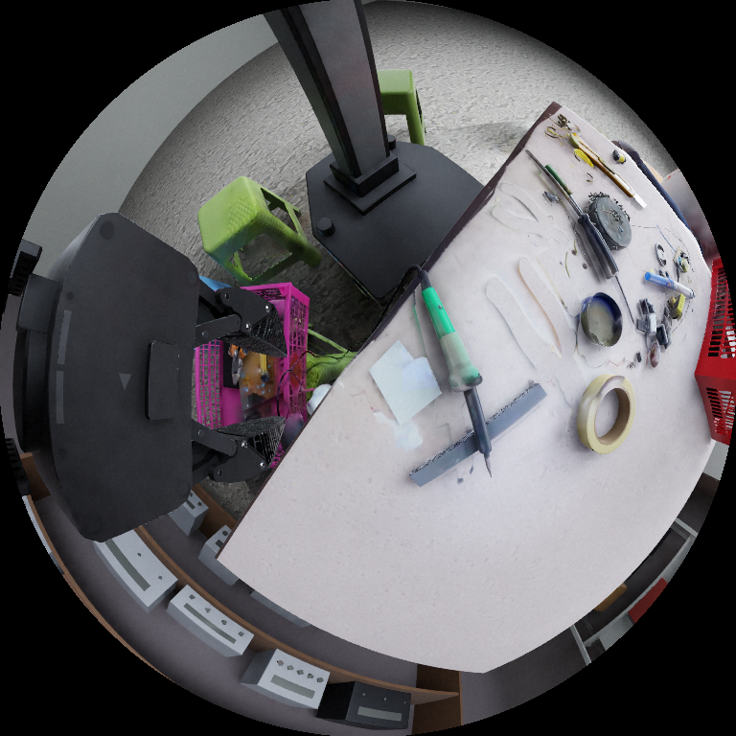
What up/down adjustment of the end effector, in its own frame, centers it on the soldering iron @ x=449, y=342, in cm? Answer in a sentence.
It's 4.1cm up in the gripper's frame.
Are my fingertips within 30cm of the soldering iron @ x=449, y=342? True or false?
True.
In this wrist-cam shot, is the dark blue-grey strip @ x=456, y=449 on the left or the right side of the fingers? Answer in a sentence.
The answer is right.
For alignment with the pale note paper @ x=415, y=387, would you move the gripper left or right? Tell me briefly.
Right, no doubt.
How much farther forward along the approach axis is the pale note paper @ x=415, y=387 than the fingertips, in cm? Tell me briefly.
Estimated 7.2cm.
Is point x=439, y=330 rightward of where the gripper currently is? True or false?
True.
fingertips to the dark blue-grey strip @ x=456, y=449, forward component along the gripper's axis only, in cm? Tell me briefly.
Close to 7.0cm.
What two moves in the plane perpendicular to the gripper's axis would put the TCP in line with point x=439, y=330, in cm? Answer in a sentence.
Shift 13.2cm right and 5.4cm up.
